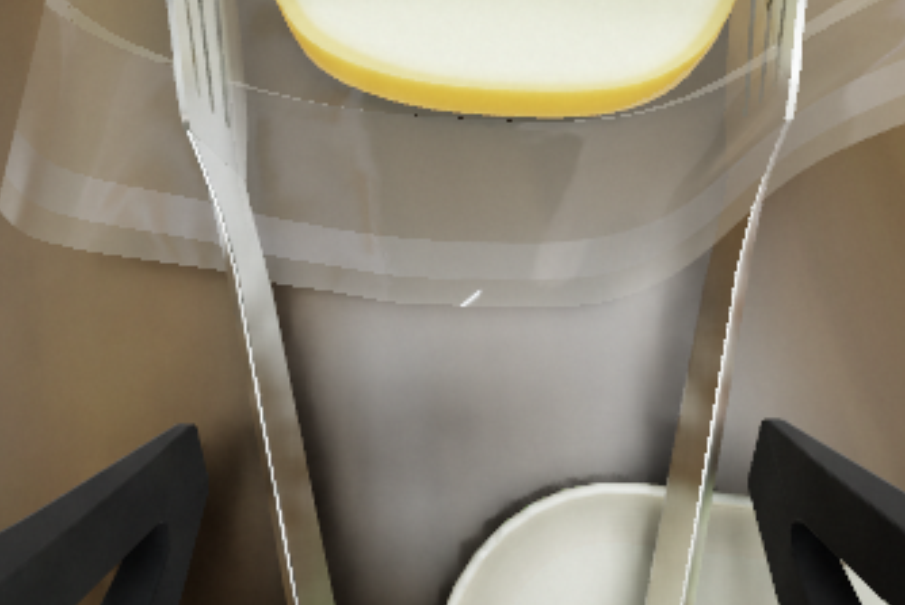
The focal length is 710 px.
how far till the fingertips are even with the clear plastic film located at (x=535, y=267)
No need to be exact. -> 4 centimeters
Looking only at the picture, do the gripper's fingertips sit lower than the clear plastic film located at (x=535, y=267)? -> yes
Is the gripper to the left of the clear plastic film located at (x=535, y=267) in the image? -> yes
